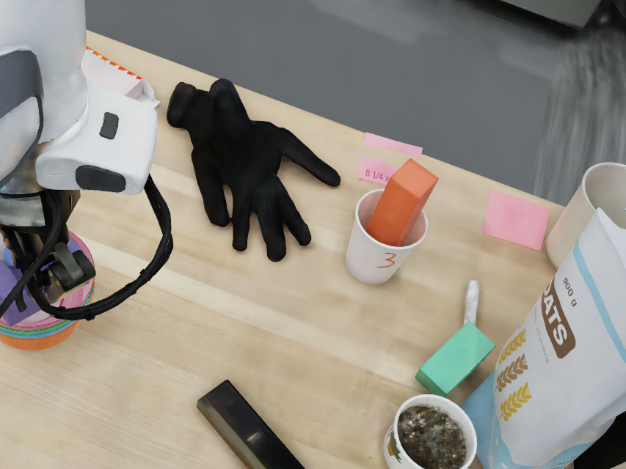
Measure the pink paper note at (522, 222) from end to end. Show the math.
Real span ≈ 7.5 cm
Endpoints: (486, 211), (545, 229)
Span in the image = √((545 − 486)² + (229 − 211)²) = 62 px
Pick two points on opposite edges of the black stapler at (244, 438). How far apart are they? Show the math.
Real span ≈ 4.1 cm
Endpoints: (232, 450), (264, 422)
Span in the image = √((264 − 232)² + (450 − 422)²) = 43 px
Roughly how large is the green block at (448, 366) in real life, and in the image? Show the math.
Real span ≈ 8.3 cm
Endpoints: (426, 389), (482, 332)
Span in the image = √((482 − 426)² + (389 − 332)²) = 80 px
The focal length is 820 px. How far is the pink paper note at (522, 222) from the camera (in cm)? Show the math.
Distance from the camera = focal length × real span / span in the image = 820 × 7.5 / 62 = 99.2 cm
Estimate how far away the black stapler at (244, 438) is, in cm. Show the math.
Distance from the camera = focal length × real span / span in the image = 820 × 4.1 / 43 = 78.2 cm
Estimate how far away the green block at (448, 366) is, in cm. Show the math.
Distance from the camera = focal length × real span / span in the image = 820 × 8.3 / 80 = 85.1 cm
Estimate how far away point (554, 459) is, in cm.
75.7
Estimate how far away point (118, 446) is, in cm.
78.0
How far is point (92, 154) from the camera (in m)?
0.507
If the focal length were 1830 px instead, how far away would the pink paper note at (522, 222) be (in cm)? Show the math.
Distance from the camera = focal length × real span / span in the image = 1830 × 7.5 / 62 = 221.4 cm
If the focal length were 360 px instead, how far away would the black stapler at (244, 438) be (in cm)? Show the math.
Distance from the camera = focal length × real span / span in the image = 360 × 4.1 / 43 = 34.3 cm
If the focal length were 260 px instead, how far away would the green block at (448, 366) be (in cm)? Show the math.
Distance from the camera = focal length × real span / span in the image = 260 × 8.3 / 80 = 27.0 cm
